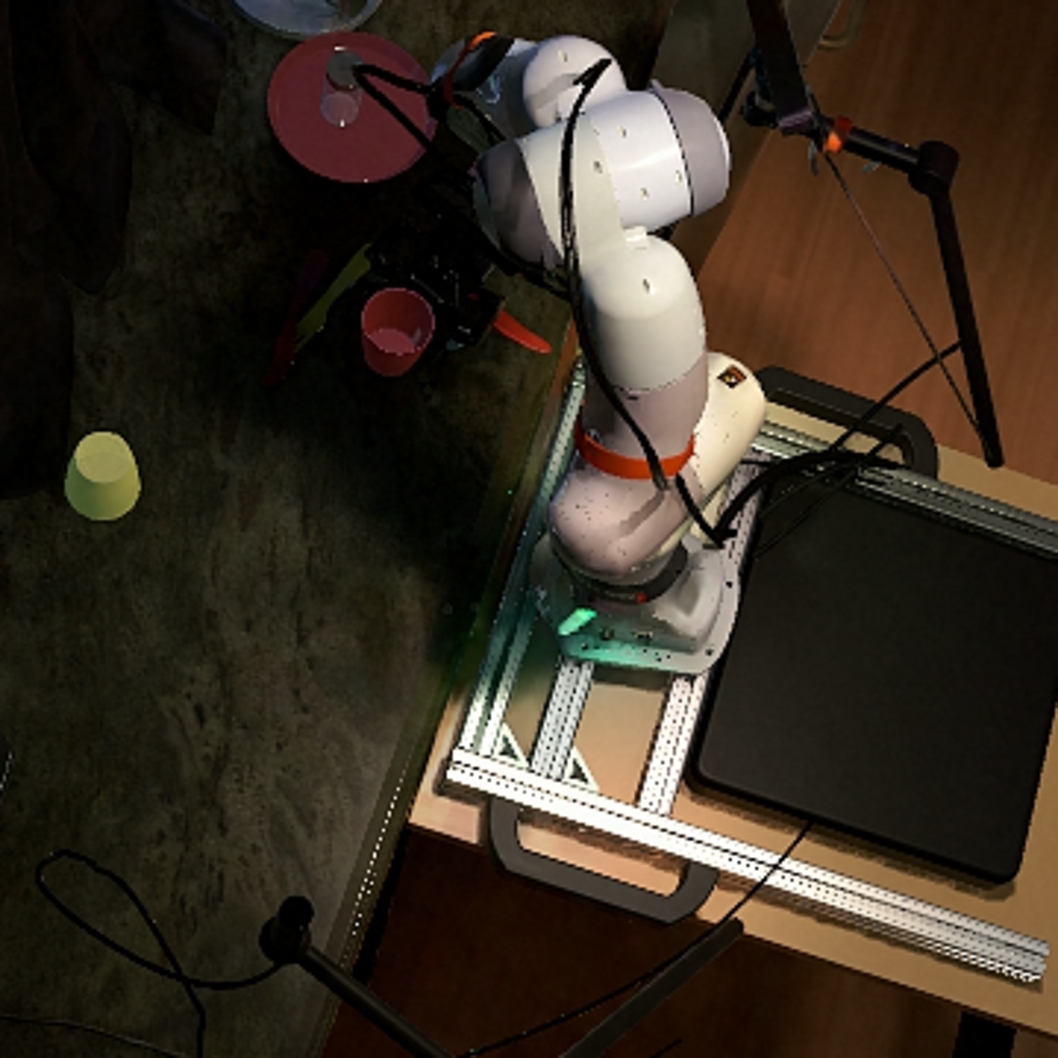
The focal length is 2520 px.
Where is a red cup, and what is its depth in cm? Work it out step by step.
Location: (392, 324)
Endpoints: (398, 288), (398, 375)
Apparent size = 375 − 288 = 87 px
True size ≈ 9.2 cm
Depth = focal length × true size / apparent size = 2520 × 9.2 / 87 = 266.5 cm
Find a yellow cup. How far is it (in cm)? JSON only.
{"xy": [110, 492], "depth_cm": 252.2}
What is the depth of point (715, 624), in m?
2.650
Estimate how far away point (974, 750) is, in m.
2.676
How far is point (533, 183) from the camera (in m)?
2.068
